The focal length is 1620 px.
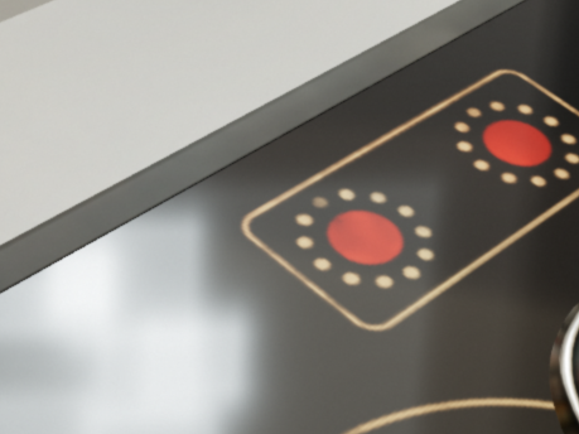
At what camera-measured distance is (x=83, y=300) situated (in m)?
0.224

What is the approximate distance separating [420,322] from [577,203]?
0.040 meters

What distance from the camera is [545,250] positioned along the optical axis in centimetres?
24.5

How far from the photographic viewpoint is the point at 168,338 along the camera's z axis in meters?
0.221

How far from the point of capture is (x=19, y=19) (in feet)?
0.897

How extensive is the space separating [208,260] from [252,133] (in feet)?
0.099

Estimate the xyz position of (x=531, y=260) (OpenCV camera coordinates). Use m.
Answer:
(0.037, 0.007, 0.243)

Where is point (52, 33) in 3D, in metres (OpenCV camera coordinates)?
(-0.040, -0.031, 0.272)

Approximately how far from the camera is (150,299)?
226mm

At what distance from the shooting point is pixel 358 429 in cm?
21.4

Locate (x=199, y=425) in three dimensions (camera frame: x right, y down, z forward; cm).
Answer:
(-1.1, 2.7, 21.1)

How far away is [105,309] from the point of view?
224 mm

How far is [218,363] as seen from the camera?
0.719 feet

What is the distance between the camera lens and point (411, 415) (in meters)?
0.217
